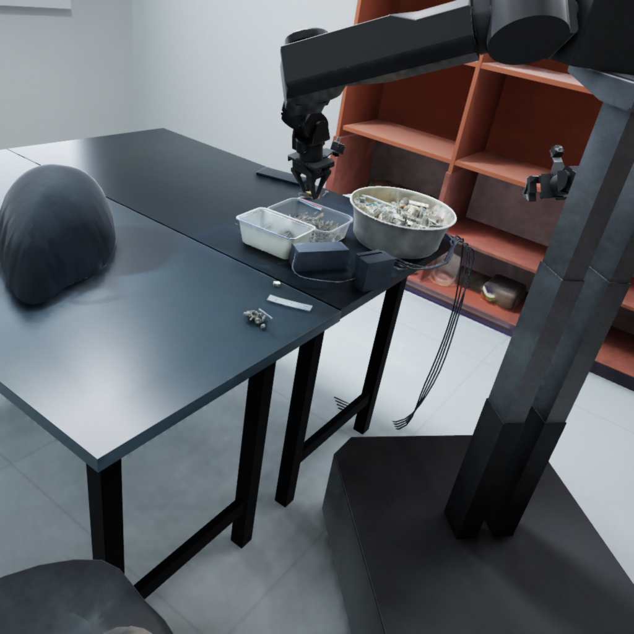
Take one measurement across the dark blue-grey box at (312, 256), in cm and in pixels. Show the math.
True size ~ 13.5 cm
Edge pixels: (289, 257), (348, 255)
Apparent size = sqrt((348 - 289)**2 + (257 - 255)**2) = 59 px
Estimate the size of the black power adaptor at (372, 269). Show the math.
True size ~ 9.6 cm
Edge pixels: (368, 290), (377, 249)
Apparent size = sqrt((377 - 368)**2 + (290 - 249)**2) = 42 px
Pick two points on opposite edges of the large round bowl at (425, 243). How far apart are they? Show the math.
True size ~ 23.3 cm
Edge pixels: (353, 211), (444, 234)
Apparent size = sqrt((444 - 353)**2 + (234 - 211)**2) = 94 px
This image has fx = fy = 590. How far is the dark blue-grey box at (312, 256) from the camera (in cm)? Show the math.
Depth = focal length * true size / apparent size = 590 * 13.5 / 59 = 135.0 cm
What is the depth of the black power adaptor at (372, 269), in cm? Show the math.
Depth = focal length * true size / apparent size = 590 * 9.6 / 42 = 134.9 cm
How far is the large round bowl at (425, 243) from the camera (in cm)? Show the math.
Depth = focal length * true size / apparent size = 590 * 23.3 / 94 = 146.2 cm
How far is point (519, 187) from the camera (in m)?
2.800
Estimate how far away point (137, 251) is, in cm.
129.6
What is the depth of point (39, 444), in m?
1.735
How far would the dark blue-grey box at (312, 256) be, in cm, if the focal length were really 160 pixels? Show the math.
Depth = focal length * true size / apparent size = 160 * 13.5 / 59 = 36.6 cm
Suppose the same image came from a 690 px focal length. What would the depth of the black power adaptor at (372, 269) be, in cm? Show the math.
Depth = focal length * true size / apparent size = 690 * 9.6 / 42 = 157.7 cm
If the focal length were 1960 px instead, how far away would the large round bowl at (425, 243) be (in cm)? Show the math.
Depth = focal length * true size / apparent size = 1960 * 23.3 / 94 = 485.8 cm
